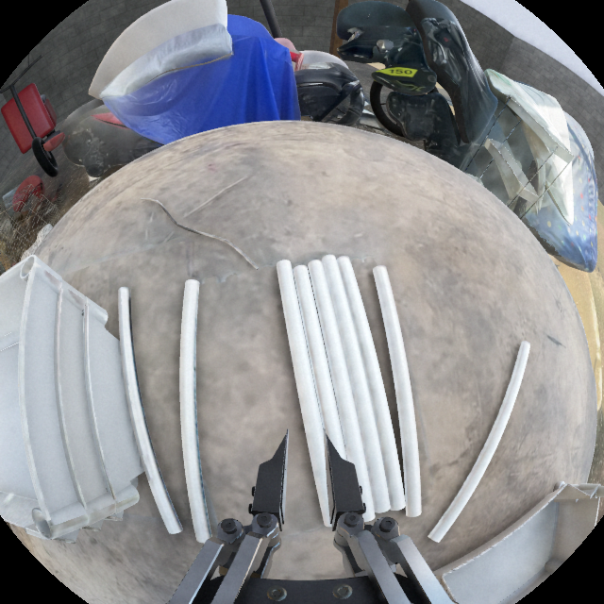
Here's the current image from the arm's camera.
please estimate depth for point (x=256, y=267)
Report lengths in cm. Return JSON. -> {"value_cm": 24.6}
What's the depth of point (x=53, y=316) in this frame in cm? Return JSON. -> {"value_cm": 11.3}
Estimate the extra distance from the camera to point (x=297, y=389) compared with point (x=251, y=570). Report lengths in cm. Return JSON. -> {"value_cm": 15.2}
Camera distance of point (x=343, y=493) in cm? Return JSON. -> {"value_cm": 8.3}
Quick one: depth of point (x=346, y=565) in cm? Return JSON. -> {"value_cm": 6.1}
Let me know the depth of point (x=76, y=428). Report lengths in cm. Return JSON. -> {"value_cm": 10.3}
